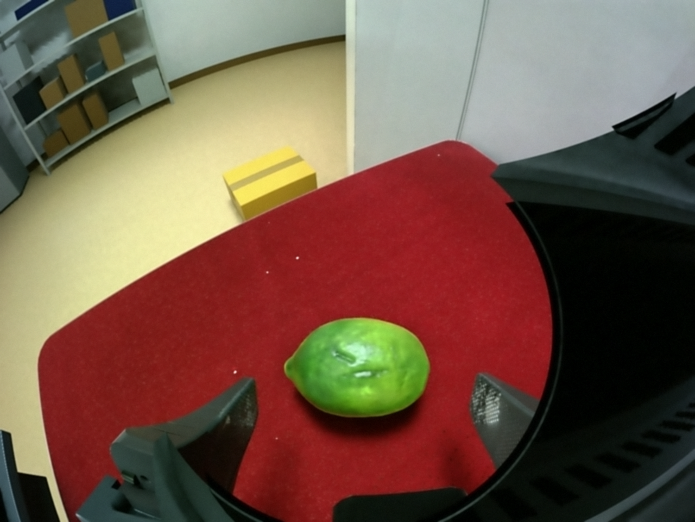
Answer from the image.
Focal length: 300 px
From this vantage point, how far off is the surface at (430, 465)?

16.3 cm

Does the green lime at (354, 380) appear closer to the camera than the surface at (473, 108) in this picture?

yes

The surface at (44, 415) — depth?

15.6 cm

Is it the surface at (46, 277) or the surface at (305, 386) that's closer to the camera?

the surface at (305, 386)

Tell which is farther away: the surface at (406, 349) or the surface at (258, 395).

the surface at (258, 395)

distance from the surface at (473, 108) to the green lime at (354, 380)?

38.2 cm

